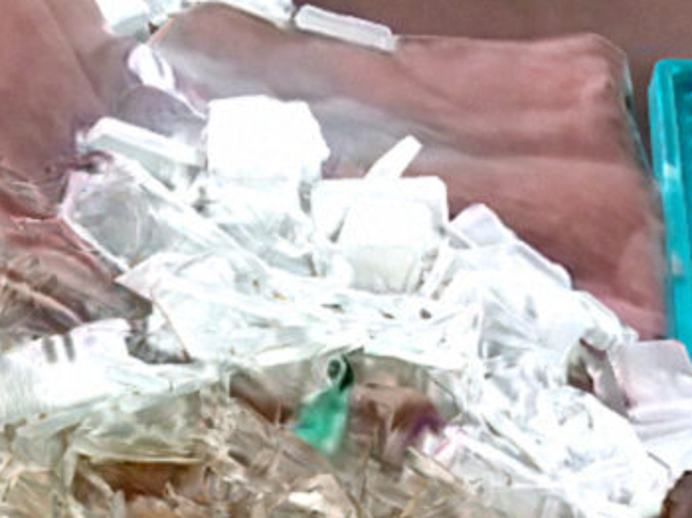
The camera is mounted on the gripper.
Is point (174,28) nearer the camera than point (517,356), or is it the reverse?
Point (517,356)
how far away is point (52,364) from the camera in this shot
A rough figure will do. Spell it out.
Twenty-eight centimetres
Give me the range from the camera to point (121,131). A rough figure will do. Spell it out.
Thirty-three centimetres
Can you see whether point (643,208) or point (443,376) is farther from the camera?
Point (643,208)
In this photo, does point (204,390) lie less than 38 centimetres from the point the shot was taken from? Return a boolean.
True
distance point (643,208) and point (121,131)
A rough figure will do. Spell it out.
Twelve centimetres
